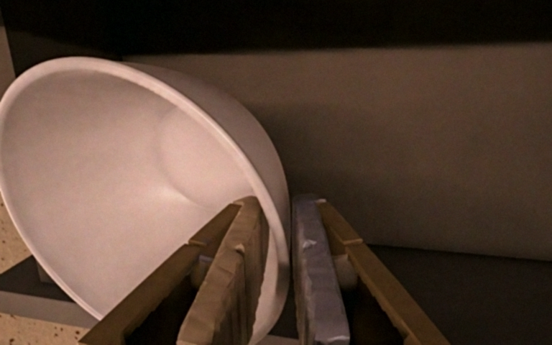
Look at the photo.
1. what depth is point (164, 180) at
It's roughly 23.3 cm from the lens.
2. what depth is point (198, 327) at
It's roughly 9.0 cm from the lens.
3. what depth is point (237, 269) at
It's roughly 11.2 cm from the lens.
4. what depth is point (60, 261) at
It's roughly 20.6 cm from the lens.
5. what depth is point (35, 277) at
It's roughly 32.0 cm from the lens.
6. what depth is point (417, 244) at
It's roughly 33.2 cm from the lens.
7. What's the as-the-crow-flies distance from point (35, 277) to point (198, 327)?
28.1 cm
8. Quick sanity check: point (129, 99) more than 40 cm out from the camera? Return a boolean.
false
